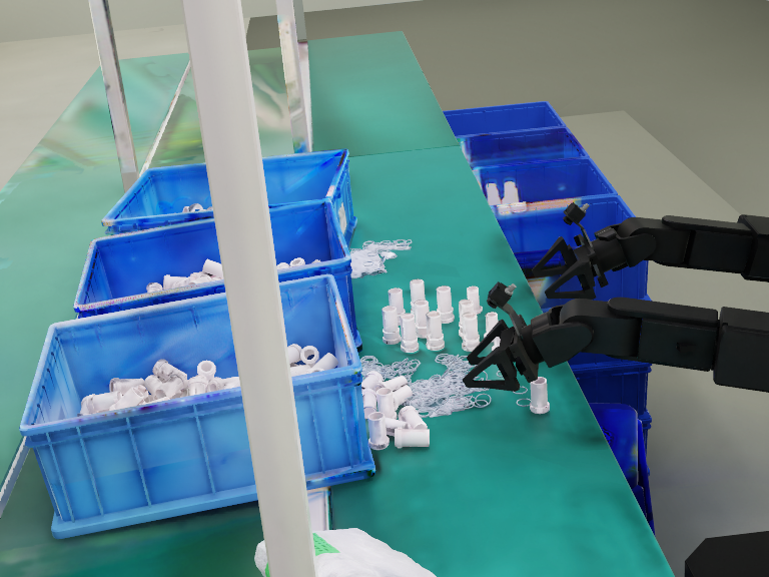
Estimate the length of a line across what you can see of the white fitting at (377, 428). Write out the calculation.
Physical size ≈ 5.5 cm
Edge pixels: (377, 411), (379, 449)
Size in pixels = √((379 - 377)² + (449 - 411)²) = 38 px
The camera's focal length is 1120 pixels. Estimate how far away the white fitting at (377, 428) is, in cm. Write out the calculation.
Depth = focal length · physical size / size in pixels = 1120 · 5.5 / 38 = 162.1 cm
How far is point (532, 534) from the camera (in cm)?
142.3
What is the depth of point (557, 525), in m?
1.436
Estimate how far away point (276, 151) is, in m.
3.231
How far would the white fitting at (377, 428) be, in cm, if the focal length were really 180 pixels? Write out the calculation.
Depth = focal length · physical size / size in pixels = 180 · 5.5 / 38 = 26.1 cm
